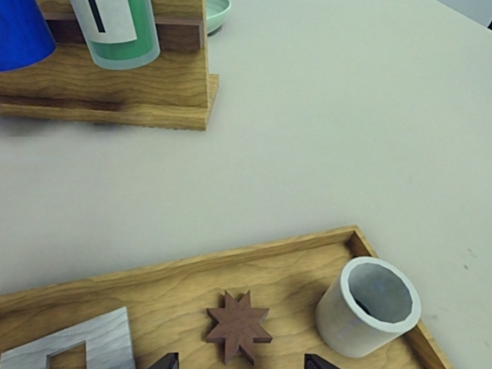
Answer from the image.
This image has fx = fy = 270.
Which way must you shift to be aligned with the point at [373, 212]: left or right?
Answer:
Right.
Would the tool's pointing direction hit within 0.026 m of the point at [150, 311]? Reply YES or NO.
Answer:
NO.
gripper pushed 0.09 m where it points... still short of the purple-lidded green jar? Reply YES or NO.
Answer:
NO.
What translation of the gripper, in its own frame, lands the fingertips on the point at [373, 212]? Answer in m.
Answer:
Right: 0.082 m / up: 0.024 m / forward: 0.078 m.
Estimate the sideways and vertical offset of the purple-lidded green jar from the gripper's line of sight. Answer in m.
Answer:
Left: 0.058 m / up: 0.122 m.
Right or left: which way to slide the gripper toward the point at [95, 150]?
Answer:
Left.
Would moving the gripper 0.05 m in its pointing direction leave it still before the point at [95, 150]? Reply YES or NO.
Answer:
YES.
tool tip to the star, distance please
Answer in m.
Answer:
0.019 m.
